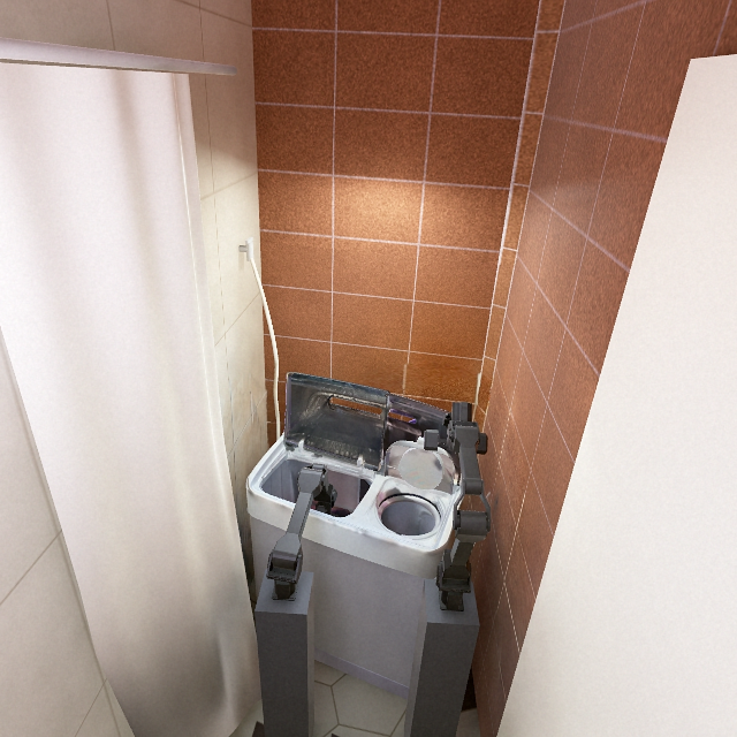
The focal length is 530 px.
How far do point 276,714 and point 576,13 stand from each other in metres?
2.181

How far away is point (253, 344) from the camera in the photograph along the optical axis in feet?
6.837

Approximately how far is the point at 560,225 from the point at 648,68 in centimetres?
47.0

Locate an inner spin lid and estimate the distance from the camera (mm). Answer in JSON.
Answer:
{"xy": [408, 453], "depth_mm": 1799}

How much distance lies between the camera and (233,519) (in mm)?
1540

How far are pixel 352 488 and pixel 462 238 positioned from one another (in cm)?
105.7

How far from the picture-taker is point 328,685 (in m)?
2.013

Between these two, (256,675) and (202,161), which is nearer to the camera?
(202,161)

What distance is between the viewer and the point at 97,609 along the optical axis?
1.071 m

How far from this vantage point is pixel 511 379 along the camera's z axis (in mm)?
1794

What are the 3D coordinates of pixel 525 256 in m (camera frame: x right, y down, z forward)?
(0.513, -0.367, 1.730)

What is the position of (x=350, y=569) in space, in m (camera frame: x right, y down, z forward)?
(-0.060, 0.681, 1.795)

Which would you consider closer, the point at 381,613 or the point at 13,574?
the point at 13,574

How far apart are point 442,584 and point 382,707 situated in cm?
87.3

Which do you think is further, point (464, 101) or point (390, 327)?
point (390, 327)

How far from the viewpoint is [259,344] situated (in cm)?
216.8

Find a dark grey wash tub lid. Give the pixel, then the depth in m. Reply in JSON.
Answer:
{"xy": [342, 439], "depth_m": 1.943}

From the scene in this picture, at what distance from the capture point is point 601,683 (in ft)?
2.951

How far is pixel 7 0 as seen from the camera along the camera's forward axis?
0.729 m
